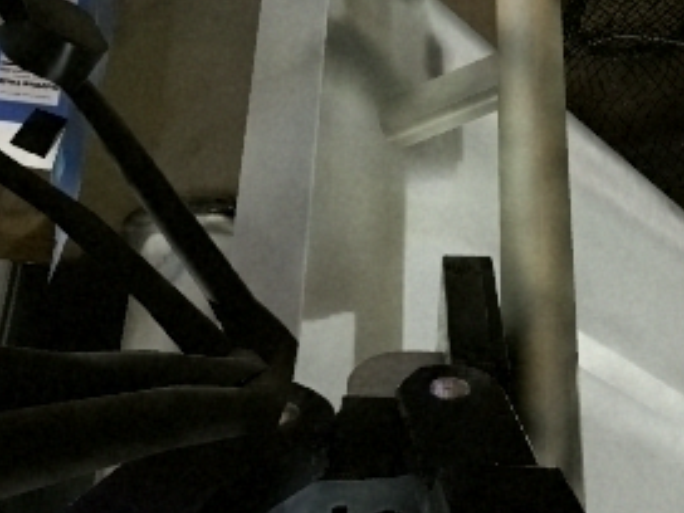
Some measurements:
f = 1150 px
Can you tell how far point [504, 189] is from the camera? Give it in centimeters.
Roughly 17.8 centimeters.

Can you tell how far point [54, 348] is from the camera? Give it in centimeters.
Roughly 148.8 centimeters.

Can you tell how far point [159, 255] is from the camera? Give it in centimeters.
Roughly 123.6 centimeters.

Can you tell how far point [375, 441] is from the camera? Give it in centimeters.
Roughly 12.6 centimeters.

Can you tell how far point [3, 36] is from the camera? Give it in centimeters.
Roughly 7.9 centimeters.

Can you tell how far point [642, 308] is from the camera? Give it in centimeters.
Roughly 27.1 centimeters.

